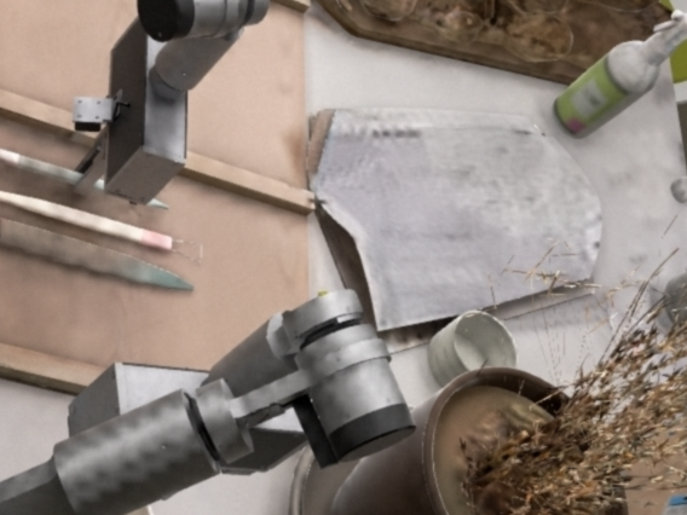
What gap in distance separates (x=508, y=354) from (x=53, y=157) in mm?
525

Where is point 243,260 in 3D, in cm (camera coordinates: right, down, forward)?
(-10.1, 0.3, 165.8)

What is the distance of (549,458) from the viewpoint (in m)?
1.48

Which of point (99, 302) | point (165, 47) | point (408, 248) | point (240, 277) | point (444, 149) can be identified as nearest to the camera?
point (165, 47)

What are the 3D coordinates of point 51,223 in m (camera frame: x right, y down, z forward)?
(-0.277, -0.033, 1.549)

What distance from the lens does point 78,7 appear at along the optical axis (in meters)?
1.69

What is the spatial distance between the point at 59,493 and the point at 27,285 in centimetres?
50.2

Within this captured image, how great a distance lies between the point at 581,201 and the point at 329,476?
548 millimetres

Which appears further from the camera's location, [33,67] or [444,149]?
[444,149]

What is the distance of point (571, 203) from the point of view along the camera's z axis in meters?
1.95

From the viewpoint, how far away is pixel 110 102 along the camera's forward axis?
4.861ft

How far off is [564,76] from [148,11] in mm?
874

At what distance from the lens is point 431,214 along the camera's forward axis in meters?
1.82

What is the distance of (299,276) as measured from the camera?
168.9 cm

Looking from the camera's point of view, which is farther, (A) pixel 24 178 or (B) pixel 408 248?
(B) pixel 408 248

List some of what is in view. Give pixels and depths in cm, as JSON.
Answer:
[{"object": "dark brown plant pot", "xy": [536, 497], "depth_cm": 140.1}, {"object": "bottle", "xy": [581, 108], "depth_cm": 199.8}]

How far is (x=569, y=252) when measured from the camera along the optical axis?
190.7 centimetres

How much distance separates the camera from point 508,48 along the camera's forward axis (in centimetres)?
201.1
